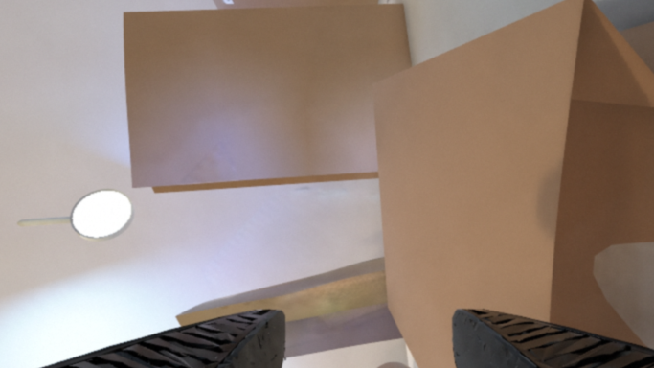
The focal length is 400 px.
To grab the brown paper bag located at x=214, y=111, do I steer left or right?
Left
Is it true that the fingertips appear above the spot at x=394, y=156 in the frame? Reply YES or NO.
NO
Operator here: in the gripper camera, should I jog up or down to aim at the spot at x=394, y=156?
Up
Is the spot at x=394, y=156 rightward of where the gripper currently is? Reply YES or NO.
YES
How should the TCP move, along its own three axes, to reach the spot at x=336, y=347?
Left: 0.9 in / down: 6.4 in / forward: 11.6 in
